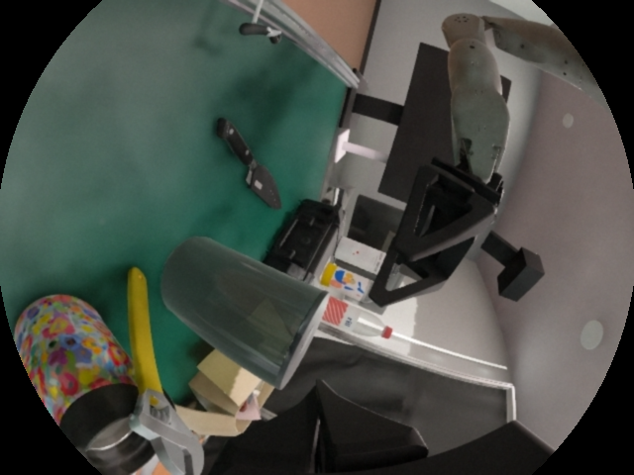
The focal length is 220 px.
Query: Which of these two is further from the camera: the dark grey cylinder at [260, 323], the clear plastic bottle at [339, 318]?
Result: clear plastic bottle
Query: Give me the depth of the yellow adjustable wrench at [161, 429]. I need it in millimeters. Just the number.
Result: 69
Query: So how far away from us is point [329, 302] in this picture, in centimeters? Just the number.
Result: 50.9
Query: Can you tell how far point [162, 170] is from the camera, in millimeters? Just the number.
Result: 178
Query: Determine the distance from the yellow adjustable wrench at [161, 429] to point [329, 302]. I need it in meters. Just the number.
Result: 0.458
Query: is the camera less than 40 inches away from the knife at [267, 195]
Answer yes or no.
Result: Yes.
